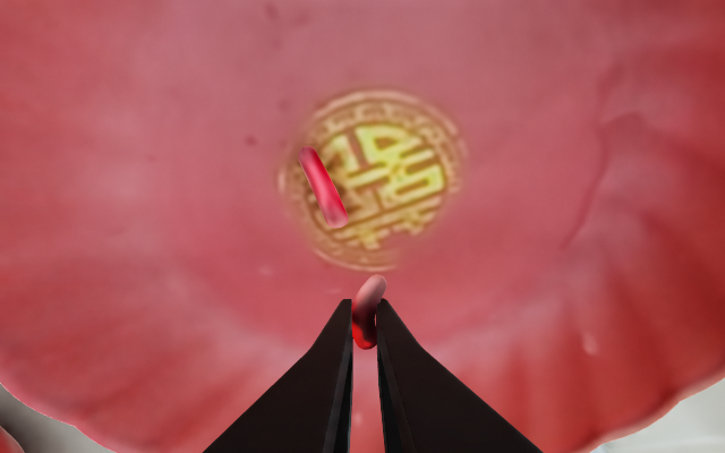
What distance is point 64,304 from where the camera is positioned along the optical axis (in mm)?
124

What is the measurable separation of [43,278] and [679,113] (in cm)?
21.0

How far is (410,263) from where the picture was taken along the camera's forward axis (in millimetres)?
150

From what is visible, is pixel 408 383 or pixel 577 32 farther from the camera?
pixel 577 32

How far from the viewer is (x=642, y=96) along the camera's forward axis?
11.3 cm

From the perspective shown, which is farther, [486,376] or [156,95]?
[486,376]

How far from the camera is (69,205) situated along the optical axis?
120 millimetres

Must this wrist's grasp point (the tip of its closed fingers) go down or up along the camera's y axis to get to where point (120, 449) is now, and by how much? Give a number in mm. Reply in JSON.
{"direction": "down", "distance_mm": 55}

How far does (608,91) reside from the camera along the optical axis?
115 millimetres

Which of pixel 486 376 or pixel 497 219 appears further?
pixel 486 376

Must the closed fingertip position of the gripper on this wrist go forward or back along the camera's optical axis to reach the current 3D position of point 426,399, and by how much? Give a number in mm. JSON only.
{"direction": "back", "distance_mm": 56}

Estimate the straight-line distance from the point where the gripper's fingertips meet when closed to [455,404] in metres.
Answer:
0.059

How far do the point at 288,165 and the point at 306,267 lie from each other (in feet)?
0.149

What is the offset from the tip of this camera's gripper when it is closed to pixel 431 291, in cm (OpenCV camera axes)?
(3.0, 0.1, 4.3)

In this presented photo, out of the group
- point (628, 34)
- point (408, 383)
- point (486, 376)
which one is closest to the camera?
point (408, 383)

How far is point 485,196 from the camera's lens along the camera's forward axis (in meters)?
0.135

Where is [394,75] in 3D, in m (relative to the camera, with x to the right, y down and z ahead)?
(0.010, -0.048, 0.113)

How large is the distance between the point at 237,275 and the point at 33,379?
7.1cm

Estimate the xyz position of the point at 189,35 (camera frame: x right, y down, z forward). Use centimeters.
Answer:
(-5.2, -5.8, 10.7)

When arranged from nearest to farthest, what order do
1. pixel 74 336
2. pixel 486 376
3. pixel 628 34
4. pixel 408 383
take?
pixel 408 383 < pixel 628 34 < pixel 74 336 < pixel 486 376

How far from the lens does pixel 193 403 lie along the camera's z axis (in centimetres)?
15.1

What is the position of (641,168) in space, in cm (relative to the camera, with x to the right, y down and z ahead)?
(9.7, -2.0, 12.3)

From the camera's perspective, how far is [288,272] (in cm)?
15.2

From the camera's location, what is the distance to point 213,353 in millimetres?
160

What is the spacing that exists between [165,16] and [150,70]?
1.7 centimetres

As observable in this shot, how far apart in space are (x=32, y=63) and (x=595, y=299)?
20.5cm

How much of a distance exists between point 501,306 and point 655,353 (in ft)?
0.181
